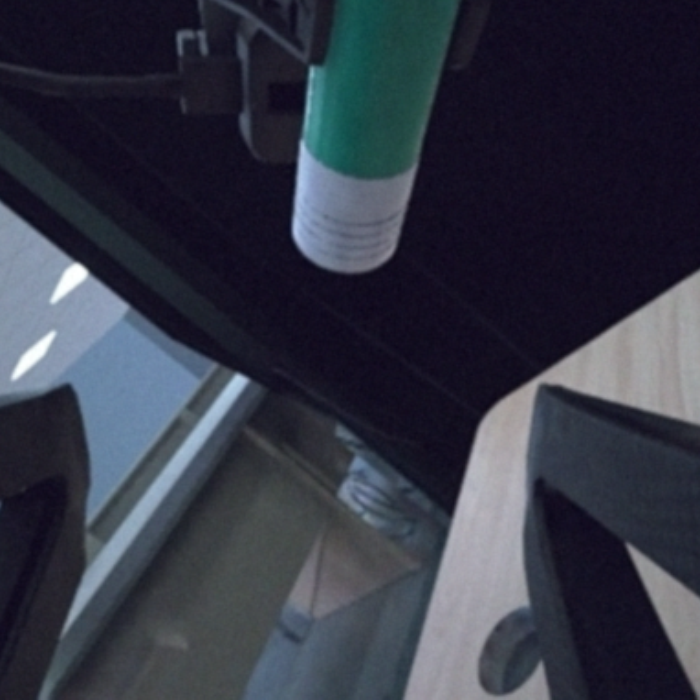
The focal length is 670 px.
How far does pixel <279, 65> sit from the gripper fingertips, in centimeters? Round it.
16 cm
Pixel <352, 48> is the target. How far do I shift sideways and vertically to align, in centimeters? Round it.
Right: 1 cm and up: 4 cm
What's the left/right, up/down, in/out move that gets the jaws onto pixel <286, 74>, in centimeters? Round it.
Left: 1 cm, up: 3 cm and forward: 15 cm
